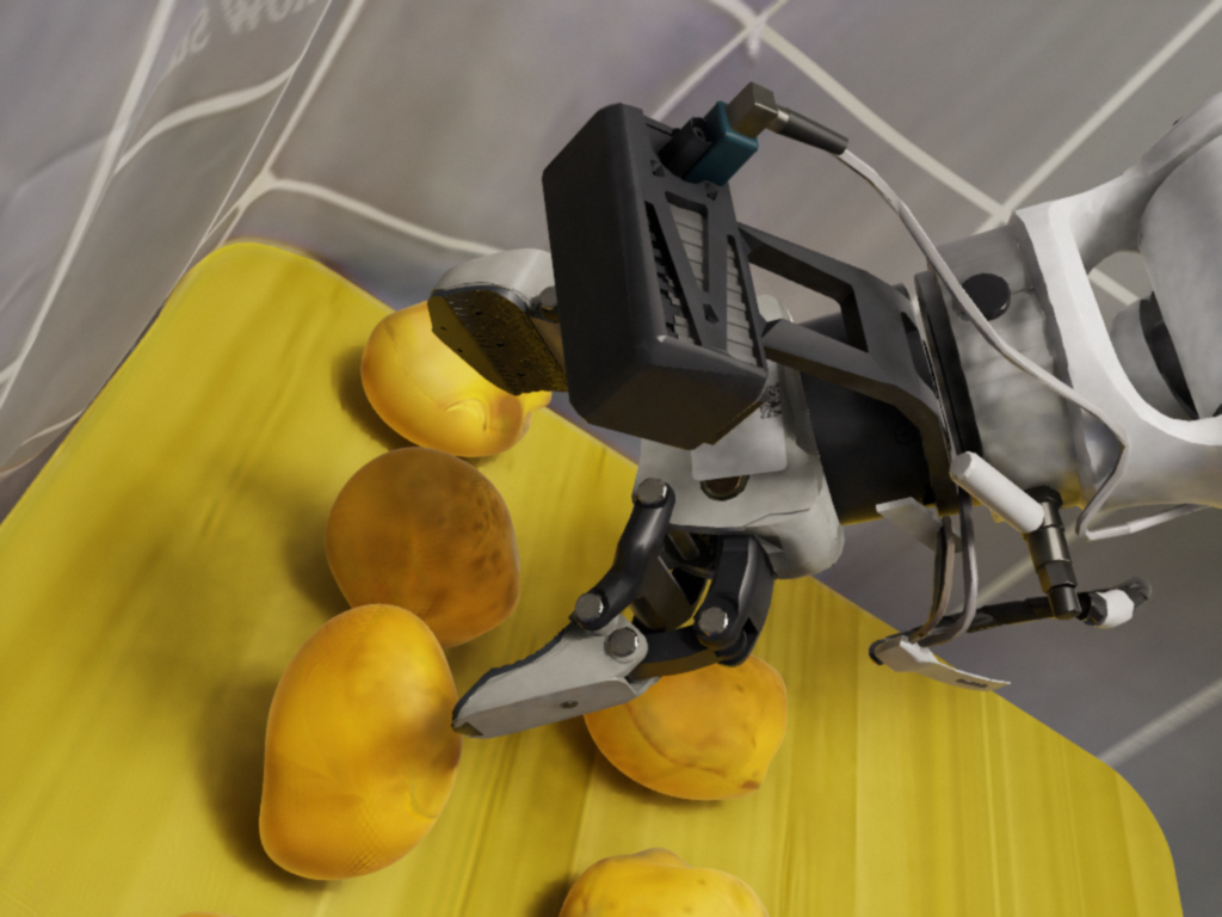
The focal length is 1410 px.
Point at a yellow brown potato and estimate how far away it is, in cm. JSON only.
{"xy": [405, 518], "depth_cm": 50.3}
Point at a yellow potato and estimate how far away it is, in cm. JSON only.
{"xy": [382, 789], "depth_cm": 41.3}
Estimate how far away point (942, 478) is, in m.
0.353
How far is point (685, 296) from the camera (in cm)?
27.5
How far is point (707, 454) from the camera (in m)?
0.370
